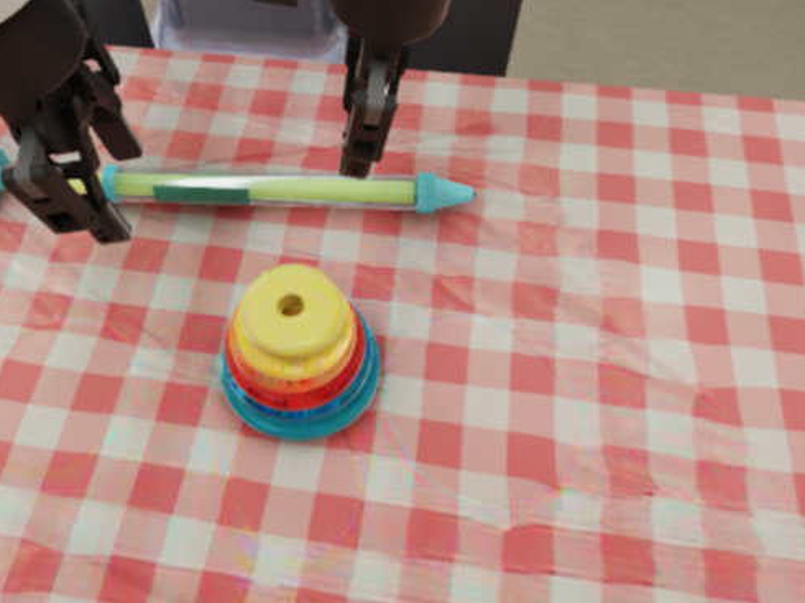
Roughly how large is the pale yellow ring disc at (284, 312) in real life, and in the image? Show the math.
Real size ≈ 6.8 cm
Endpoints: (240, 312), (345, 312)
Size in the image = 345 - 240 = 105 px
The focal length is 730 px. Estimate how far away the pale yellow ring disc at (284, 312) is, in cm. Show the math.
Distance = focal length · real size / size in the image = 730 · 6.8 / 105 = 47.3 cm
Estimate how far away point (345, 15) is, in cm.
42.3
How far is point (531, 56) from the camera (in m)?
1.709
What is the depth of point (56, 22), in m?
0.361
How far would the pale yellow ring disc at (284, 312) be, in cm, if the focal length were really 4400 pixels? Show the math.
Distance = focal length · real size / size in the image = 4400 · 6.8 / 105 = 285.0 cm
